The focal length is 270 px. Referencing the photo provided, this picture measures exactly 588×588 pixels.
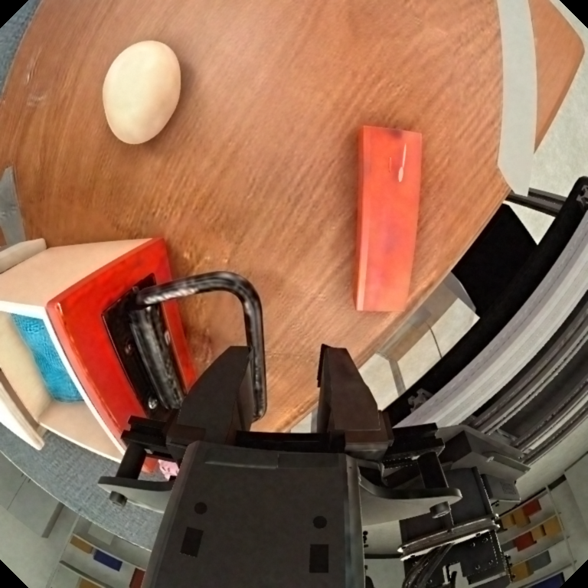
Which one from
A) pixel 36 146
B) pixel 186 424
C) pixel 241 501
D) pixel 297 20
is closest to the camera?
pixel 241 501

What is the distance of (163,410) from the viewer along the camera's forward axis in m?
0.14

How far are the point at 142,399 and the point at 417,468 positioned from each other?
25.3 centimetres

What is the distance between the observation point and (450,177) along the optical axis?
0.12m

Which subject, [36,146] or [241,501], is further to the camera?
[36,146]

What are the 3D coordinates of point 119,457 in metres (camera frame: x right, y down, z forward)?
(-0.106, 0.099, 0.121)

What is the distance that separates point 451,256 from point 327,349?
0.10 meters

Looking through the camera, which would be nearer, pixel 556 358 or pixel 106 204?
pixel 106 204

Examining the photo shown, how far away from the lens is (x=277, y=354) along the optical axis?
0.583 feet

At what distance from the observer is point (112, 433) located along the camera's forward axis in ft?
0.34

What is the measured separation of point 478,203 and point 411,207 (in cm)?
4.9

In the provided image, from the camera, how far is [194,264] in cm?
15.3

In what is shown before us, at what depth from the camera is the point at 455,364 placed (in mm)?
220

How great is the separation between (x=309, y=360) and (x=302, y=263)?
0.07 meters

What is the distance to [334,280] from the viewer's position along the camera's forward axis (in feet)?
0.49

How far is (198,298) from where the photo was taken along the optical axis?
0.16 metres

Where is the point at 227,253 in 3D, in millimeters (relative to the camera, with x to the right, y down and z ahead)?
(-38, -23, 149)
